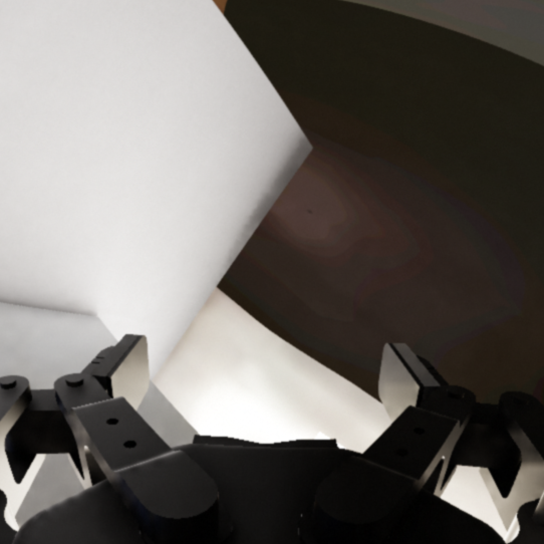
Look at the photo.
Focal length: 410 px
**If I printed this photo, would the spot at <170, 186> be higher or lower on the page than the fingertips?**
higher

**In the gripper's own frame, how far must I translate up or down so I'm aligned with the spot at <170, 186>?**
up 6.3 cm

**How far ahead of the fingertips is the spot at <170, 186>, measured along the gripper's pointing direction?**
30.0 cm

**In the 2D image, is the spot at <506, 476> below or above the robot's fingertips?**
below

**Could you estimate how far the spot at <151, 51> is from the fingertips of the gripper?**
30.4 cm

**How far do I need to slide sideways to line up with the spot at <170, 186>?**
left 10.4 cm

